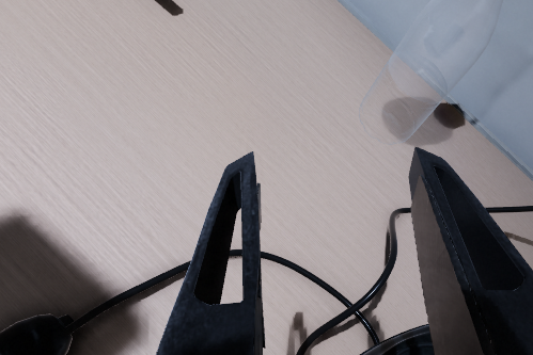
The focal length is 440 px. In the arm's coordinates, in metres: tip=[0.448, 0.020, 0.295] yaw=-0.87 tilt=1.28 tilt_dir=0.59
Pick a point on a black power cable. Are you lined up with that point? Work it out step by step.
Black power cable: pixel (25, 344)
Spot straight below the gripper: (216, 334)
Error right in the picture ≈ -0.100 m
Error up in the picture ≈ -0.012 m
Picture right, in the arm's axes = (cos(yaw), sin(yaw)) = (cos(-0.87), sin(-0.87)) = (0.645, -0.764)
Picture up, in the arm's axes = (-sin(yaw), cos(yaw)) = (0.764, 0.645)
Move = error right · picture right + error up · picture up = -0.100 · (0.645, -0.764) + (-0.012) · (0.764, 0.645) = (-0.074, 0.069) m
Target = tip + move = (0.448, 0.020) + (-0.074, 0.069) = (0.374, 0.089) m
Distance to move = √((-0.074)² + 0.069²) = 0.101 m
Lined up (within 0.02 m)? 0.101 ≥ 0.02, so no
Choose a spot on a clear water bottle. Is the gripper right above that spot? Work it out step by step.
Clear water bottle: pixel (453, 48)
Spot straight below the gripper: (216, 334)
Error right in the picture ≈ 0.141 m
Error up in the picture ≈ 0.182 m
Picture right, in the arm's axes = (cos(yaw), sin(yaw)) = (cos(-0.87), sin(-0.87)) = (0.645, -0.764)
Picture up, in the arm's axes = (-sin(yaw), cos(yaw)) = (0.764, 0.645)
Move = error right · picture right + error up · picture up = 0.141 · (0.645, -0.764) + 0.182 · (0.764, 0.645) = (0.230, 0.010) m
Target = tip + move = (0.448, 0.020) + (0.230, 0.010) = (0.678, 0.030) m
Distance to move = √(0.230² + 0.010²) = 0.230 m
Lined up (within 0.02 m)? 0.230 ≥ 0.02, so no
